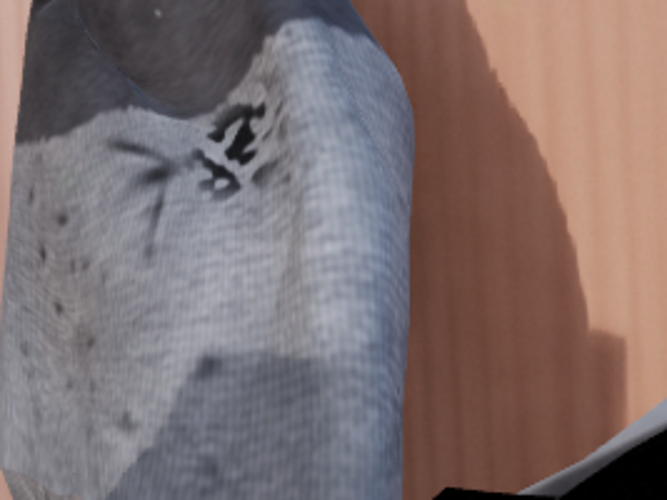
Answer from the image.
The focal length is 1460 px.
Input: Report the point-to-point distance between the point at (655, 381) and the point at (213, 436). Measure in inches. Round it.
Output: 2 in
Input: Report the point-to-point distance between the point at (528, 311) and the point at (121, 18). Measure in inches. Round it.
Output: 2 in
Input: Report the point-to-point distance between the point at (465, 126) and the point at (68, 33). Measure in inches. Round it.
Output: 2 in
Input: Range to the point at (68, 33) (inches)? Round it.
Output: 6 in
